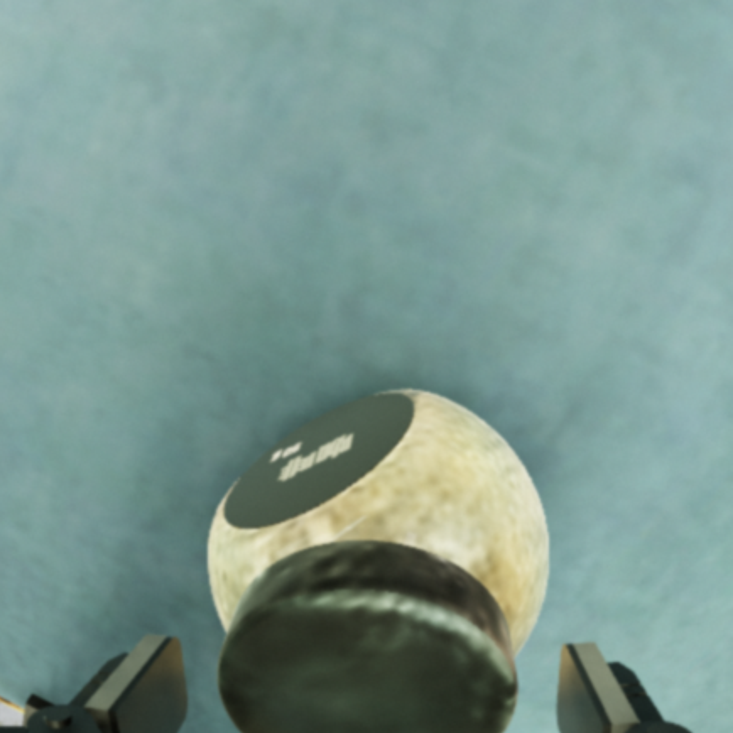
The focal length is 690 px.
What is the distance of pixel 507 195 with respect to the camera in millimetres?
191

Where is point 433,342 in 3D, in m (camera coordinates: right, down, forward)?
(0.020, -0.007, 0.207)

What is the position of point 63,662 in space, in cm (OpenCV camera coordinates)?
(-13.6, 13.0, 26.7)

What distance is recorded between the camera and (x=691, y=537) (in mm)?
224

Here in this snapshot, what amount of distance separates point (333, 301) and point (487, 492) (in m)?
0.079

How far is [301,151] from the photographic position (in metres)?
0.191

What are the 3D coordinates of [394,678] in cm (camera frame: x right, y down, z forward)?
(0.5, 6.3, 13.0)

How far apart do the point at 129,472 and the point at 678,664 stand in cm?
22.7

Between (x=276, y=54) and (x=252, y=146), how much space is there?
0.090ft

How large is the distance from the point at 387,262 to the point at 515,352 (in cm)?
4.7

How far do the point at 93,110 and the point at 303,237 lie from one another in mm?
77

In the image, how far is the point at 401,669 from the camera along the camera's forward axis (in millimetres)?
129

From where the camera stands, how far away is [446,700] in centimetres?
13.1

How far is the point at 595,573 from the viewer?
0.231m

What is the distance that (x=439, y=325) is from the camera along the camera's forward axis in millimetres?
205

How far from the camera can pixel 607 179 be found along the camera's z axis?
0.613 feet

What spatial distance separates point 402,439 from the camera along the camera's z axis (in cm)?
16.0

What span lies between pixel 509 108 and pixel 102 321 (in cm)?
14.1
